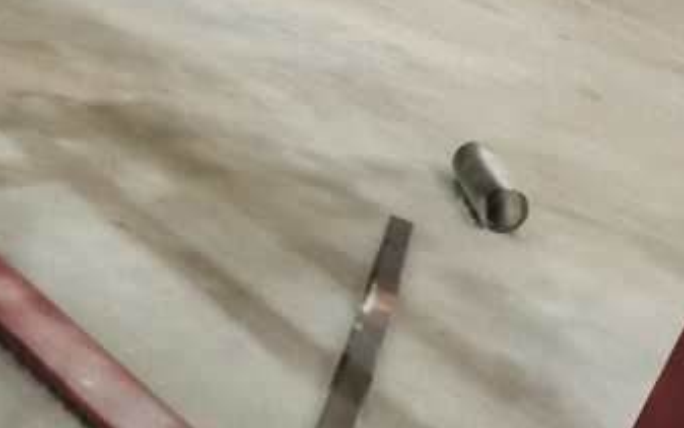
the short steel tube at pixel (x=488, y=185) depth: 0.759 m
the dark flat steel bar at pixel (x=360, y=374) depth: 0.525 m
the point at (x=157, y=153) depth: 0.688 m
